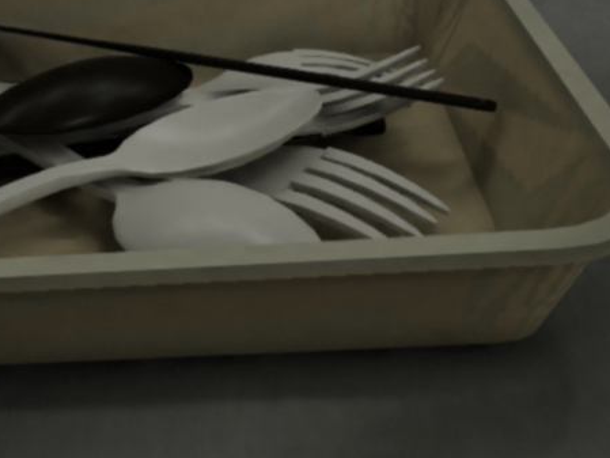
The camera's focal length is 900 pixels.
Q: does the white spoon seen at (238, 116) exceed 40 centimetres in distance from the camera
A: no
Q: farther from camera: the black spoon seen at (118, 79) or the spot at (406, 442)?
A: the black spoon seen at (118, 79)
Q: Which is nearer in depth, the spot at (197, 339) or the spot at (11, 171)?
A: the spot at (197, 339)
Q: Which is at a greater distance from the camera, the spot at (470, 214) or the spot at (300, 428)?
A: the spot at (470, 214)
Q: Assess if the spot at (200, 120) is at a larger distance from the camera than the spot at (42, 359).
A: yes
